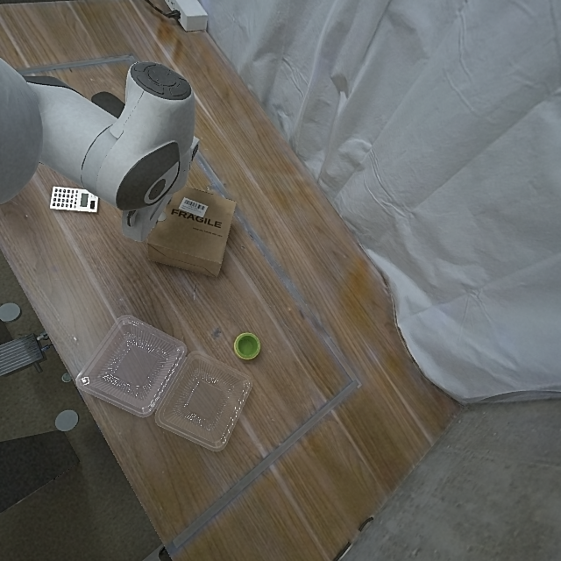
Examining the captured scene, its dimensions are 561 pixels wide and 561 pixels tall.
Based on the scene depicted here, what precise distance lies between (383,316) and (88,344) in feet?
2.218

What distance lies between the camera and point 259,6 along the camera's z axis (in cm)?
81.7

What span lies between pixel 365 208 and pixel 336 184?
0.129m

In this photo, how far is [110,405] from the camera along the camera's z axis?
598mm

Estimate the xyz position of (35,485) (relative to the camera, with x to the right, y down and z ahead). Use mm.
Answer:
(-607, 507, 813)

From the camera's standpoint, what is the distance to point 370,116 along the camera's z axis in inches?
29.22

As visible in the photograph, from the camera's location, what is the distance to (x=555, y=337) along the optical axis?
0.608 m

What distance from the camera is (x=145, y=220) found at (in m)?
0.513

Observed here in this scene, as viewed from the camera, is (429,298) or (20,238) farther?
(429,298)

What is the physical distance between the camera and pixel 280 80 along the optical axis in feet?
3.028

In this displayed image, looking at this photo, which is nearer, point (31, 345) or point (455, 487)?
point (455, 487)

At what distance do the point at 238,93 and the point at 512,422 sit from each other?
109.0cm

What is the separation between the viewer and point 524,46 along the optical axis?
18.58 inches

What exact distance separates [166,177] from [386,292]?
659 mm

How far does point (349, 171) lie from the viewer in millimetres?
861

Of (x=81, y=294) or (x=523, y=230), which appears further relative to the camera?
(x=81, y=294)

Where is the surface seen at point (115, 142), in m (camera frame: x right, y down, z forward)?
(-0.186, -0.155, 0.368)
